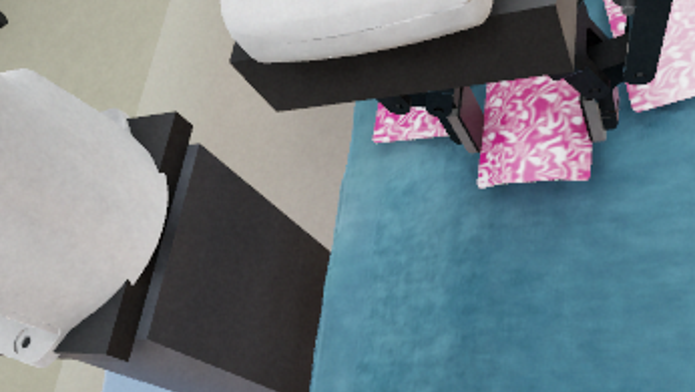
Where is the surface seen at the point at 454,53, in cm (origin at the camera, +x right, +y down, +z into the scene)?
(2.8, -3.6, 17.6)

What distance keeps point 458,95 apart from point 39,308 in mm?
275

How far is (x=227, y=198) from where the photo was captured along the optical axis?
0.505 meters

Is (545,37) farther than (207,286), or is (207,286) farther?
(207,286)

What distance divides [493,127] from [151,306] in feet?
0.785

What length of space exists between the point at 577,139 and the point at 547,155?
16mm

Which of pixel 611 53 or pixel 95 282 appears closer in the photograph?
pixel 611 53

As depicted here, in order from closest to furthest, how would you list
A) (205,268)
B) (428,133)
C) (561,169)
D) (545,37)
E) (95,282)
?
(545,37), (561,169), (428,133), (95,282), (205,268)

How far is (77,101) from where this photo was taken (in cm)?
45.7

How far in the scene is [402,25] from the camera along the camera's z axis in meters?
0.155

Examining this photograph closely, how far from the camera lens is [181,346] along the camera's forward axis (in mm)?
448

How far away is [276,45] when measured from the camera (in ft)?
0.559

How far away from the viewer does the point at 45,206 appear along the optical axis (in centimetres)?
38.6

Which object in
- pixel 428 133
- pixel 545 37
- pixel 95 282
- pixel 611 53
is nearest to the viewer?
pixel 545 37

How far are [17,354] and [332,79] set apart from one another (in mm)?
343

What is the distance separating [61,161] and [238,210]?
0.146m

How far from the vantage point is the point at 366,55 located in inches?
7.20

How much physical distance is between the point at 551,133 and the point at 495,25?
0.178 m

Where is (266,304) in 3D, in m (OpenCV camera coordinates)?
(-0.063, 0.086, 0.535)

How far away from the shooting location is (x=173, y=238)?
1.482ft

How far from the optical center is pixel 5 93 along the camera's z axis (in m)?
0.381

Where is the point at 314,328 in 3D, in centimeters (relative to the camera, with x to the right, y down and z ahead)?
(-2.9, 11.8, 59.6)

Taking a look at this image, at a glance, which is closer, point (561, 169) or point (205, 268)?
point (561, 169)
